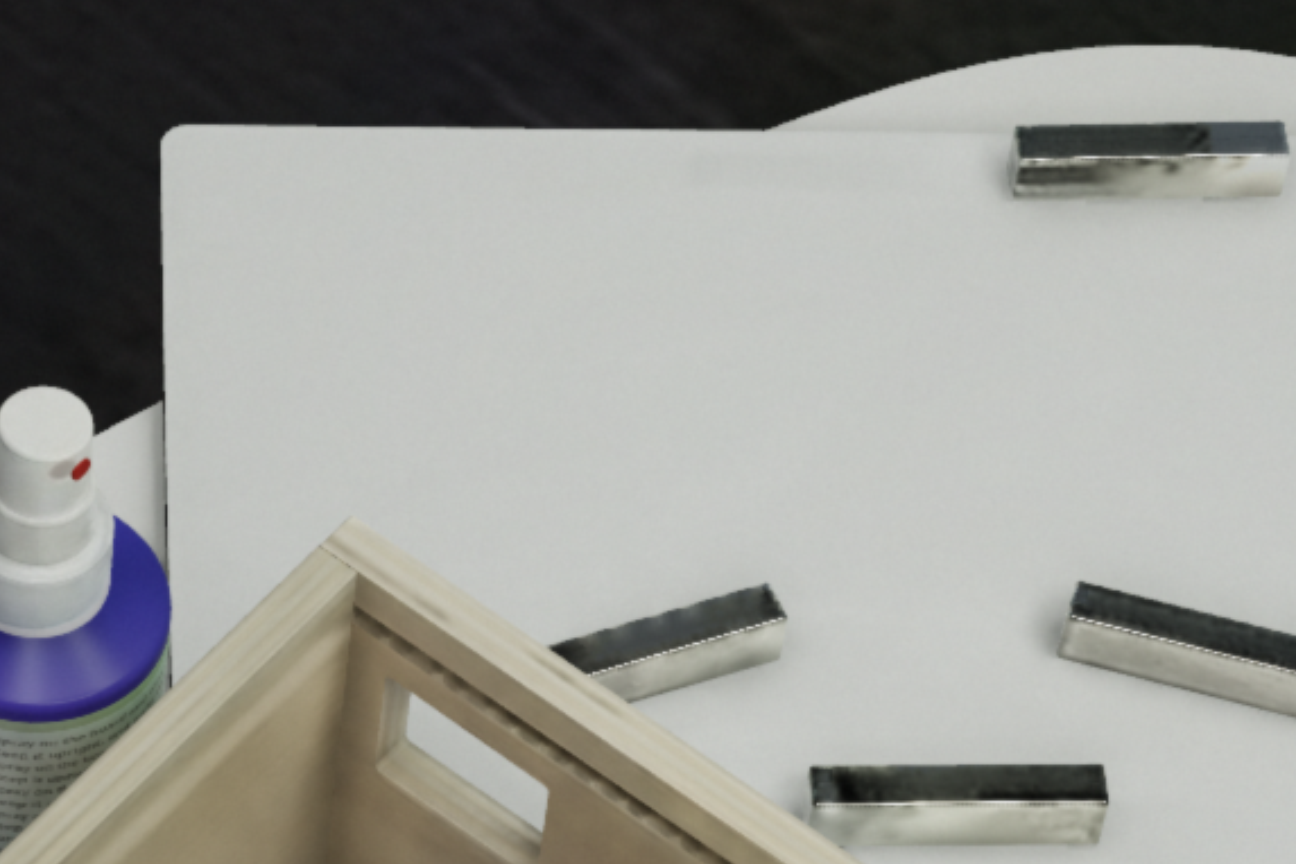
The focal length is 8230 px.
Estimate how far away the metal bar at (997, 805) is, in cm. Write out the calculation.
Physical size: about 6.2 cm
Endpoints: (801, 805), (1108, 805)
Size in pixels = 1108 - 801 = 307 px
Distance = focal length * physical size / size in pixels = 8230 * 6.2 / 307 = 166.2 cm
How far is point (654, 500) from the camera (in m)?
1.713
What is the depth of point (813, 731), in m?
1.679
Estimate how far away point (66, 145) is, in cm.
277.5
